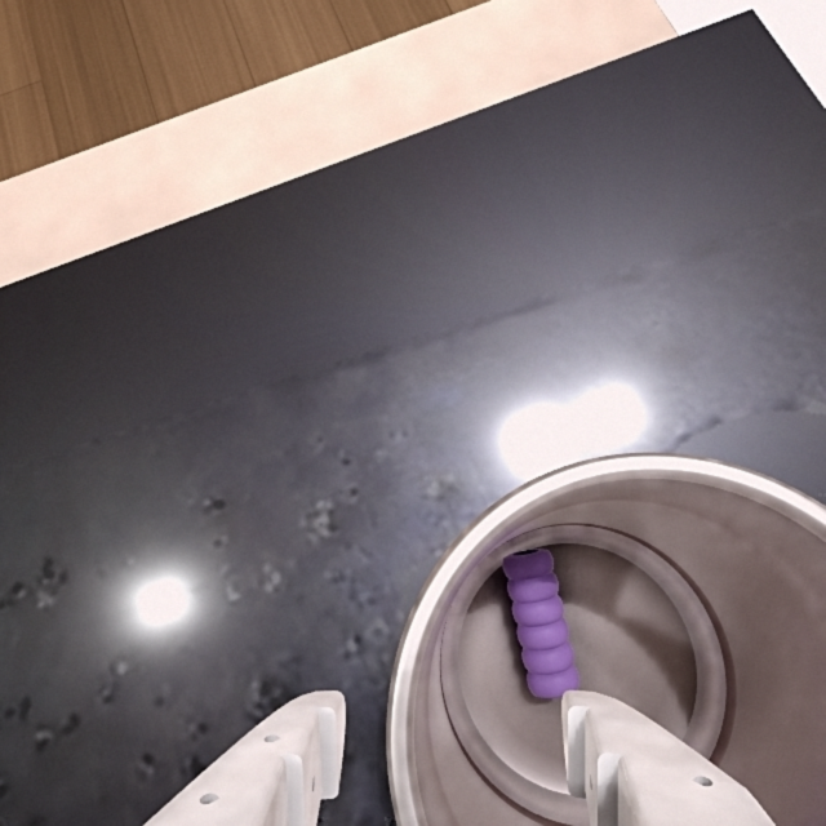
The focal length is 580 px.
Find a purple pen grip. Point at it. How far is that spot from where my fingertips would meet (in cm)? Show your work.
Where the fingertips would meet: at (445, 708), depth ≈ 7.9 cm
Purple pen grip: at (538, 603), depth ≈ 15.6 cm
Ahead = object depth − fingertip depth = 15.6 − 7.9 = 7.7 cm
Right of the fingertips ≈ 2.9 cm
Down from the fingertips ≈ 1.1 cm
Distance = √(ahead² + right² + down²) = √(7.7² + 2.9² + 1.1²) = 8.3 cm
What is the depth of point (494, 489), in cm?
19.7
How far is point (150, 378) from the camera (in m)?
0.219
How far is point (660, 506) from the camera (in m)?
0.120
